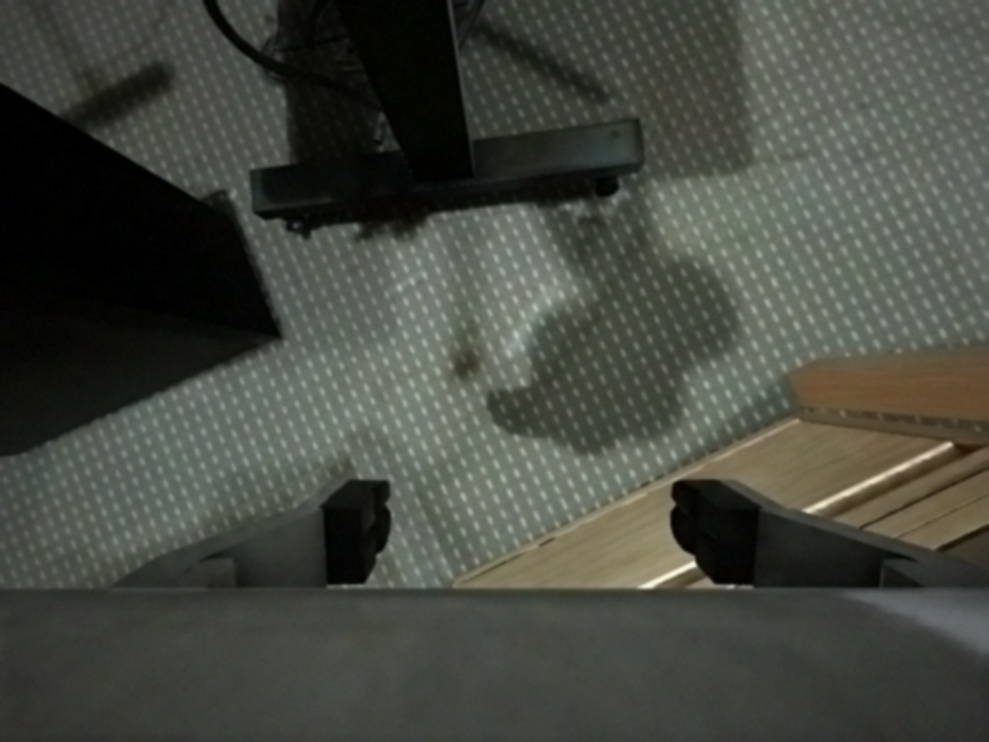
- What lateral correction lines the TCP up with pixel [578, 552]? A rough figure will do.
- About 0.11 meters to the right.
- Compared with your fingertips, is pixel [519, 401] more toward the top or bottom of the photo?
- Pixel [519, 401] is nearer the top of the photo than the fingertips.
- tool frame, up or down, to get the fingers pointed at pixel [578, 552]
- Move the gripper down.
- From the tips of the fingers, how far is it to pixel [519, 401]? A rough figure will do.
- I estimate 0.44 meters.
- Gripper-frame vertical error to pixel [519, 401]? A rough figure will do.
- Move the gripper 0.05 meters down.
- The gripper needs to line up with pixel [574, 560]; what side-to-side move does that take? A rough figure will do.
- About 0.10 meters to the right.
